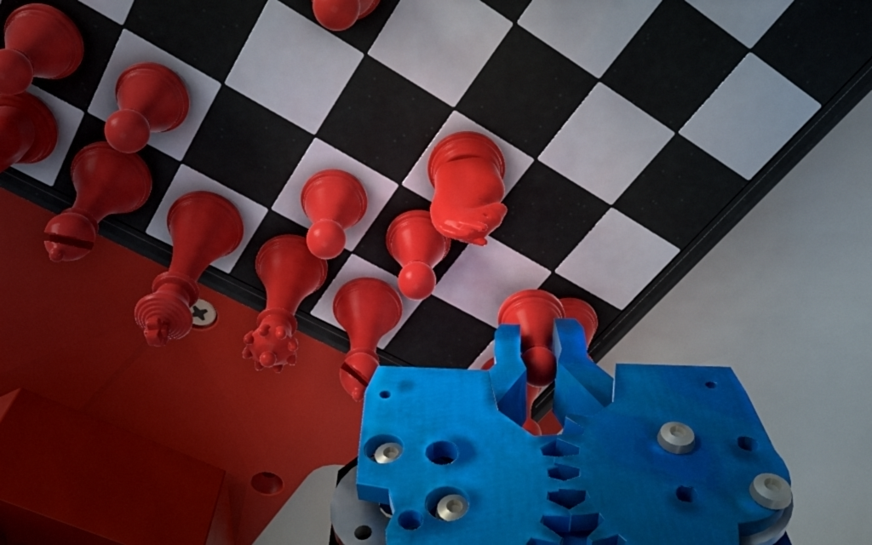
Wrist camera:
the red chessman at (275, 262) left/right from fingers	Left: 4.6cm.
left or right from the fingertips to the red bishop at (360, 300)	Left.
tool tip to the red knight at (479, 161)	3.6cm.
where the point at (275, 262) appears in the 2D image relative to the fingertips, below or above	Above.
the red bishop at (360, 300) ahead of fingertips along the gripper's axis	1.9cm.
